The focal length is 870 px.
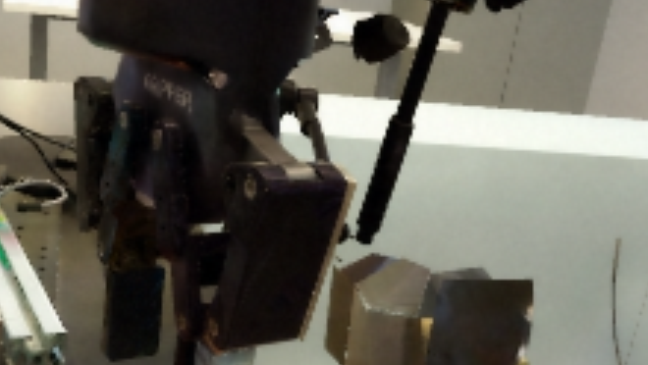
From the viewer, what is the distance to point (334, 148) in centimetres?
187.2

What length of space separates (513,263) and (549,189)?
7.52 inches

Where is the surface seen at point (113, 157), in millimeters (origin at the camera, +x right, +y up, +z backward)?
(-72, 8, -291)

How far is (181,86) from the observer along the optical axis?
0.864 feet

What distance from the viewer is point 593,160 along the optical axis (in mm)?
2042

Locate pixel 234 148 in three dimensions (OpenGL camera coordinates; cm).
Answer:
(-2.6, 0.9, -24.7)

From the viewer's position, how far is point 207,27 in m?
0.241

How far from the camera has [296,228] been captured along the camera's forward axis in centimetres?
23.5

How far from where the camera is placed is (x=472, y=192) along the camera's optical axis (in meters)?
1.989

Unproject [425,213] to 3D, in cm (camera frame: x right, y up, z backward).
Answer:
(22.7, -7.2, -197.6)

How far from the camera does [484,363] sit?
1.336 meters

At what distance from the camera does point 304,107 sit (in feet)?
3.024

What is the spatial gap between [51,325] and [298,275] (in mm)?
398

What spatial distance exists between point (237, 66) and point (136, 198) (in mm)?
75

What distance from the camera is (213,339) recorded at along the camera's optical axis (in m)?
0.249
